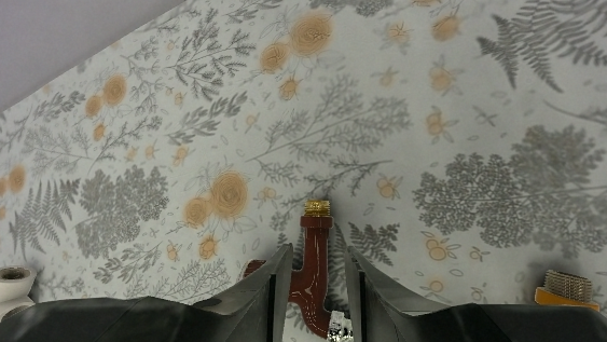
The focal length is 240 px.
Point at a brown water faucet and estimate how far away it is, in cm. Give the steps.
Location: (315, 287)
Opposite edges: (302, 215), (324, 338)
Span in pixels = √((324 - 302)² + (338 - 215)²) = 125 px
Real span ≈ 9.3 cm
Depth = focal length · real span / span in pixels = 240 · 9.3 / 125 = 17.9 cm
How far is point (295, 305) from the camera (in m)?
0.210
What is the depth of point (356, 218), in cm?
20.1
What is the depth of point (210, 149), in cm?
25.1
